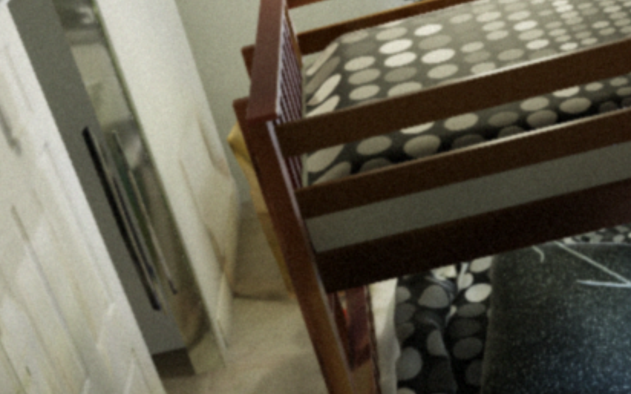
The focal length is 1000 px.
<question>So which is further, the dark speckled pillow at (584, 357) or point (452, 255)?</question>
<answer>Comparing point (452, 255) and the dark speckled pillow at (584, 357), the more distant object is the dark speckled pillow at (584, 357).</answer>
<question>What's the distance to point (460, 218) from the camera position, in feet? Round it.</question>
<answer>The z-distance from the camera to point (460, 218) is 7 feet.</answer>
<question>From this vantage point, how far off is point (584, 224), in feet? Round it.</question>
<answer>In this image, the depth of point (584, 224) is roughly 7 feet.</answer>
